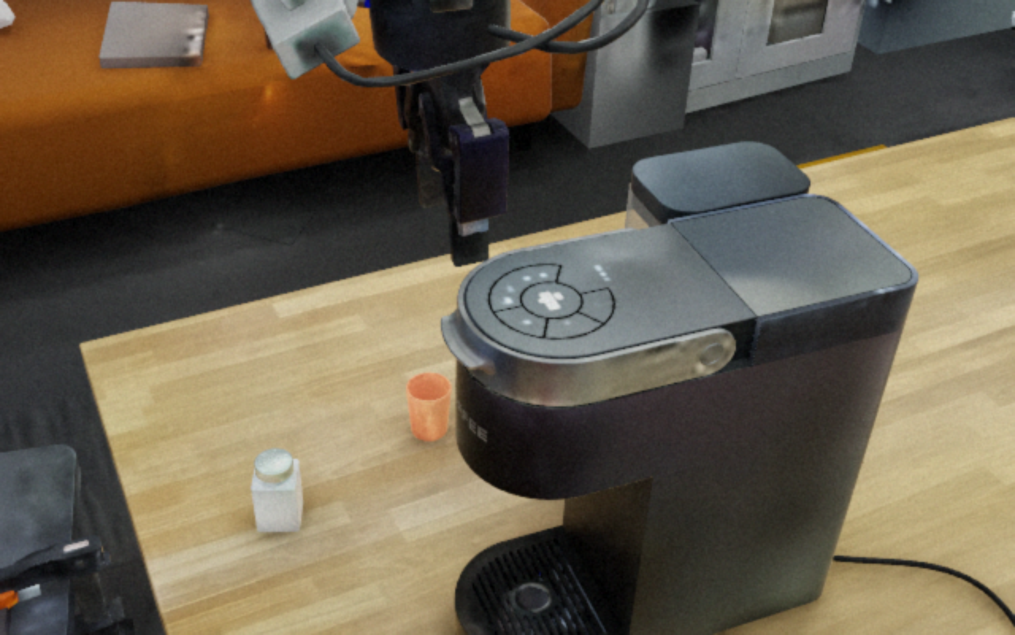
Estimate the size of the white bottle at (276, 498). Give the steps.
True span ≈ 7.2 cm
Edge pixels: (276, 447), (276, 531)
Span in the image = 531 - 447 = 84 px
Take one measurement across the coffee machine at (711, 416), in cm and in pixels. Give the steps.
True span ≈ 29.0 cm
Edge pixels: (455, 427), (878, 409)
Span in the image = √((878 - 455)² + (427 - 409)²) = 423 px
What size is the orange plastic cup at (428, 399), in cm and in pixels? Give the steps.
True span ≈ 6.1 cm
Edge pixels: (428, 373), (428, 440)
Span in the image = 440 - 373 = 67 px
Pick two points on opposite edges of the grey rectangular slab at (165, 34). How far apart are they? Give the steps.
True span ≈ 21.1 cm
Edge pixels: (103, 34), (205, 34)
Span in the image = 205 - 103 = 102 px
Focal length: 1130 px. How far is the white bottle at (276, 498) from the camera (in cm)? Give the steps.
Distance = focal length × true span / span in the image = 1130 × 7.2 / 84 = 96.9 cm
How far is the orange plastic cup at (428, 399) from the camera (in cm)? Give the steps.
Distance = focal length × true span / span in the image = 1130 × 6.1 / 67 = 102.9 cm
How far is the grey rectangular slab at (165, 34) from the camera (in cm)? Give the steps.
Distance = focal length × true span / span in the image = 1130 × 21.1 / 102 = 233.8 cm
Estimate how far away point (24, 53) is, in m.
2.35
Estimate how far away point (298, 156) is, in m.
2.49
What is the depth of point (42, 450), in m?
0.99
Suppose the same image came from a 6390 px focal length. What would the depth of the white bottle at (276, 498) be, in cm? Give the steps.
Distance = focal length × true span / span in the image = 6390 × 7.2 / 84 = 547.7 cm
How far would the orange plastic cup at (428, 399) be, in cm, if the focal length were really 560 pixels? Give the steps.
Distance = focal length × true span / span in the image = 560 × 6.1 / 67 = 51.0 cm
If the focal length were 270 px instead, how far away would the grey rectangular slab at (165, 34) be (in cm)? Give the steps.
Distance = focal length × true span / span in the image = 270 × 21.1 / 102 = 55.9 cm
